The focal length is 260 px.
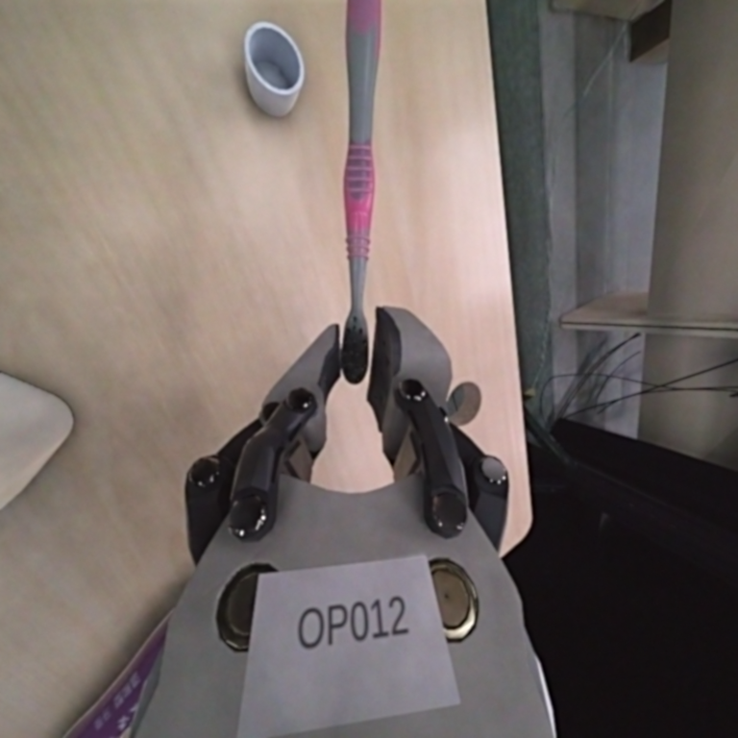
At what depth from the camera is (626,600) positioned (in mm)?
969

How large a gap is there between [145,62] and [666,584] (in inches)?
64.93

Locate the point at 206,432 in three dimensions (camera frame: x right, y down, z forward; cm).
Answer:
(-11.0, 4.3, 17.8)

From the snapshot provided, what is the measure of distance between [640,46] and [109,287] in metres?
2.048

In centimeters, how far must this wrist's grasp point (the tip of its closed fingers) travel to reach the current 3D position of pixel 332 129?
14.9

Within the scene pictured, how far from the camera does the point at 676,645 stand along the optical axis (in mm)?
854

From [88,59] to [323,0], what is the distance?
0.134m

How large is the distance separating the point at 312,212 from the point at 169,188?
8.0 centimetres

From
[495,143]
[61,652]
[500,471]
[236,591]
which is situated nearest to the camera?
[236,591]

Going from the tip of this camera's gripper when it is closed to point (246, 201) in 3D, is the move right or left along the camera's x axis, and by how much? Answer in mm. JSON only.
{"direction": "left", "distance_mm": 69}

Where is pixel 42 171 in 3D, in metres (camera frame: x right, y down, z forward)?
(-0.156, -0.094, 0.127)

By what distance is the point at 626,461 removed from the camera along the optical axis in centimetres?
97.6

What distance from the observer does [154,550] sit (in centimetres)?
17.9

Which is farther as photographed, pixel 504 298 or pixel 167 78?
pixel 504 298

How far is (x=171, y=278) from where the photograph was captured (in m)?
0.155

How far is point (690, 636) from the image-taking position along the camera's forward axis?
84.0 centimetres

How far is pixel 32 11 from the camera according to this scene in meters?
0.117

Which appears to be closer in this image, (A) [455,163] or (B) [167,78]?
(B) [167,78]

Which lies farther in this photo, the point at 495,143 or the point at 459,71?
the point at 495,143

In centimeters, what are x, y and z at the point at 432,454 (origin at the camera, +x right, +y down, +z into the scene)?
(1.6, 2.1, 6.7)

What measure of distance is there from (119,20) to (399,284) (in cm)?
19.8

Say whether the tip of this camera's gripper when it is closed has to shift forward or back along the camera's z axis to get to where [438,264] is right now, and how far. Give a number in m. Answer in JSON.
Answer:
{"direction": "forward", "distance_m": 0.102}

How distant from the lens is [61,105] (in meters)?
0.125

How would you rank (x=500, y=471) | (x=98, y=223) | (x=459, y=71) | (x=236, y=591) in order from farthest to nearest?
(x=459, y=71) > (x=98, y=223) > (x=500, y=471) > (x=236, y=591)

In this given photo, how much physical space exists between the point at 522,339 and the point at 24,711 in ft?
4.606

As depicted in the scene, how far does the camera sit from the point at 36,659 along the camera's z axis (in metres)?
0.163

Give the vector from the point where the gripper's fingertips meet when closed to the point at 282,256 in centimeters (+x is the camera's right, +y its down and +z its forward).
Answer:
(-5.1, -5.7, 4.8)
